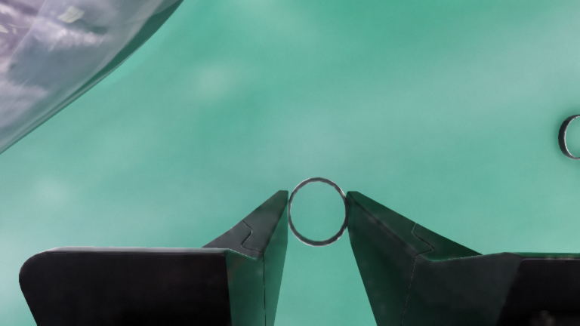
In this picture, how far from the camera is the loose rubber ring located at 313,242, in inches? I'd say 4.3 in.
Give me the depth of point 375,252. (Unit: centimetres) 7.8 cm or so.
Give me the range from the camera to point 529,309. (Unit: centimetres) The depth is 3.7 cm.
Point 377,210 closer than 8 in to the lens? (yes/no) Yes.
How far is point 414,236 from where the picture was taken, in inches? Estimated at 2.6 in.
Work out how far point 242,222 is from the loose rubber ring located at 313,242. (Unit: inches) Roughly 1.8 in.
